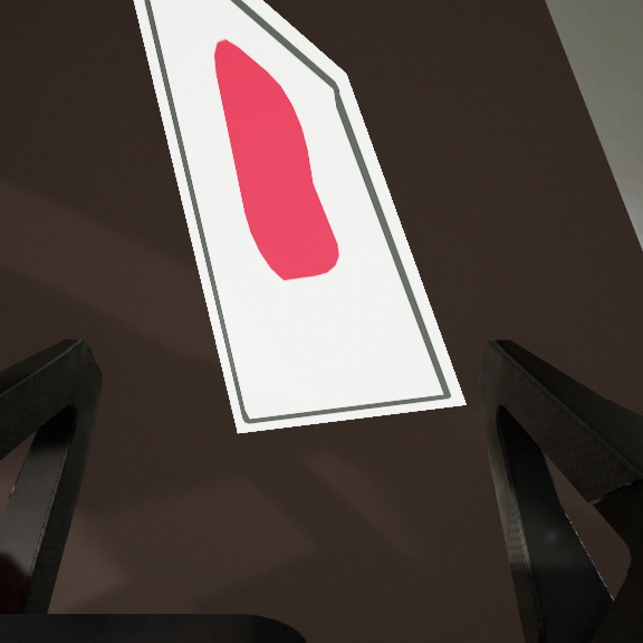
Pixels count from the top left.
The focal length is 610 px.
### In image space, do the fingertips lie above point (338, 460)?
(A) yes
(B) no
(A)

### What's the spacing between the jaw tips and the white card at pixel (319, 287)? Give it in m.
0.018 m.

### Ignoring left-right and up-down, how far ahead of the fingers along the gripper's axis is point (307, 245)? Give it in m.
0.014 m.

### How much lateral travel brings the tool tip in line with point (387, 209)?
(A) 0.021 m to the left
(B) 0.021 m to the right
(B)

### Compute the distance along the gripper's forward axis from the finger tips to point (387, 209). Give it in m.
0.016 m.

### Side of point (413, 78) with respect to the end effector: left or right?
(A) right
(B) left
(A)

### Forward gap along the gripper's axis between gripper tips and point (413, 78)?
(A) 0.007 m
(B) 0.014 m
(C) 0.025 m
(C)

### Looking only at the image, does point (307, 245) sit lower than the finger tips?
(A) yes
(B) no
(B)

